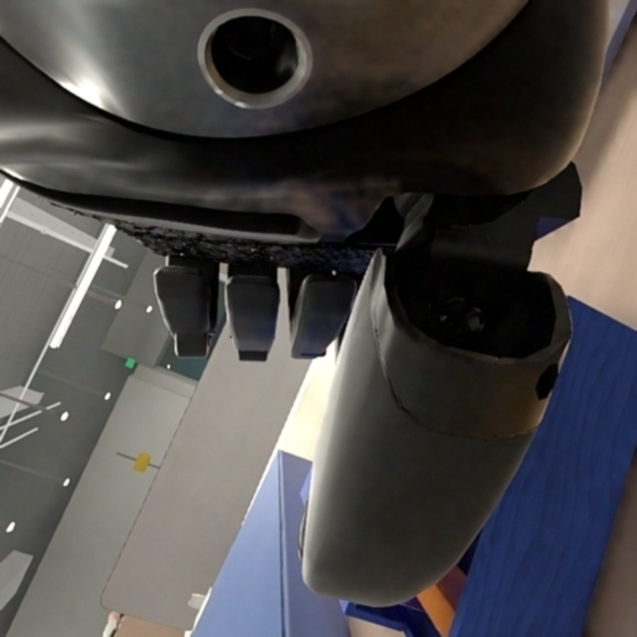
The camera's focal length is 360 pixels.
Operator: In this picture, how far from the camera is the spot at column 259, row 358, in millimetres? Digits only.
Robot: 127
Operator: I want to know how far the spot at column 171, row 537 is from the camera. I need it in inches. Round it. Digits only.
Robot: 42
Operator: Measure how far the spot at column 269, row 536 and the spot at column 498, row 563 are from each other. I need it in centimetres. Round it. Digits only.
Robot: 18
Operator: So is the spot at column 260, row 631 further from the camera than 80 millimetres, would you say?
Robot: Yes.
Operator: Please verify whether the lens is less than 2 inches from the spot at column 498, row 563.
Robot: No.
